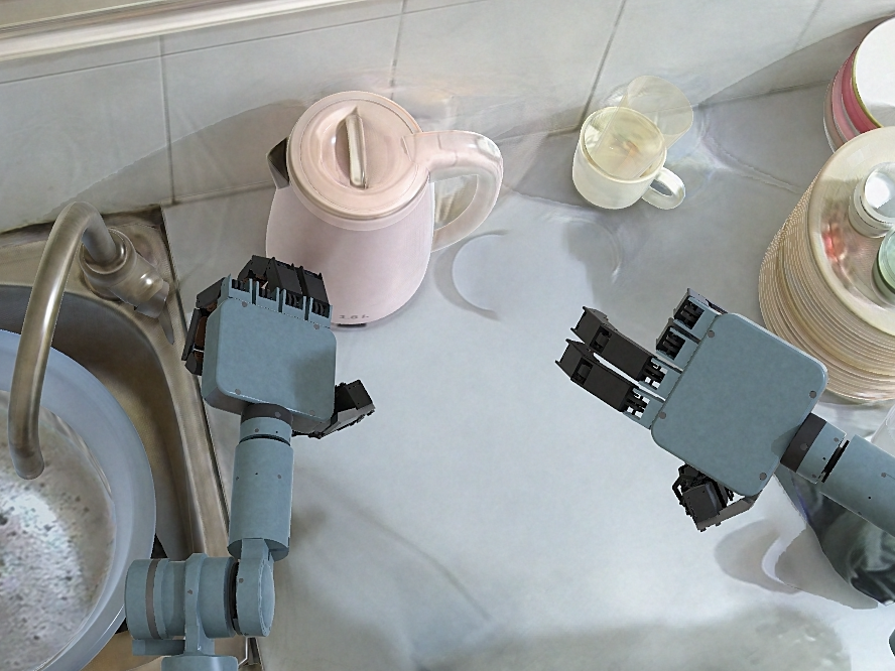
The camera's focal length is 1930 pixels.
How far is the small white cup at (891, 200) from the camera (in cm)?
167.3
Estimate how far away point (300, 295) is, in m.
1.63
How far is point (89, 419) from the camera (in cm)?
181.8
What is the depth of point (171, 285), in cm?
179.9
